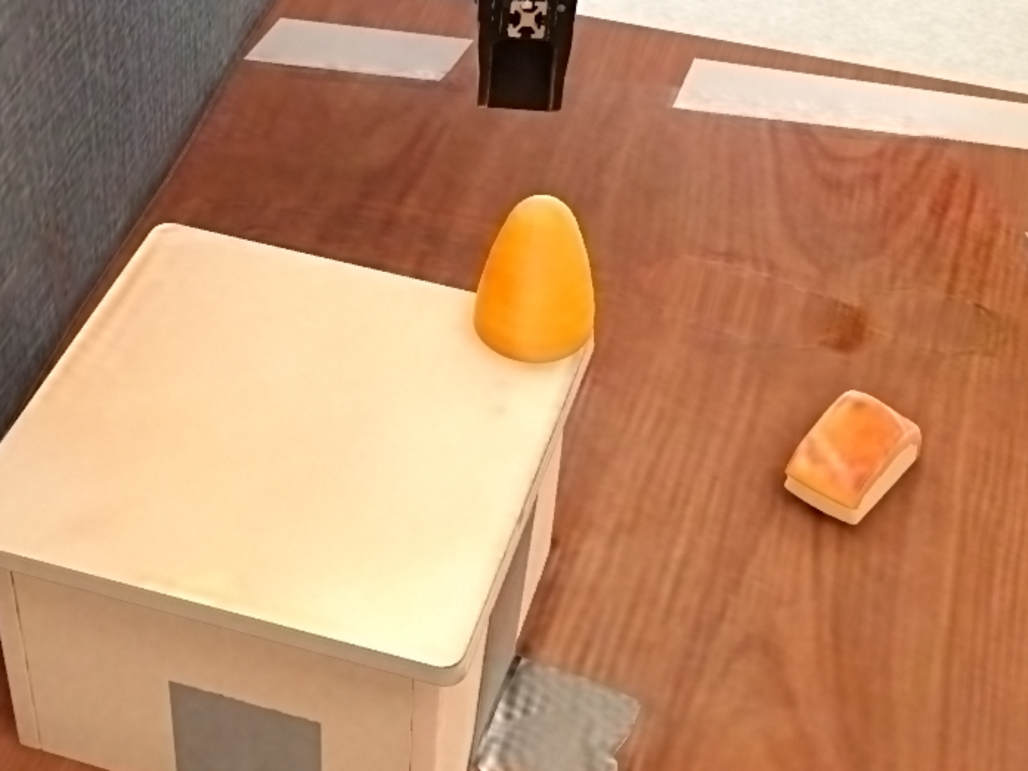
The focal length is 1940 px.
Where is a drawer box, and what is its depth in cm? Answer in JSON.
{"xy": [285, 637], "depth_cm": 49.4}
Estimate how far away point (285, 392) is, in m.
0.556
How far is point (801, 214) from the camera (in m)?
0.794
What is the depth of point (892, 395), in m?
0.714
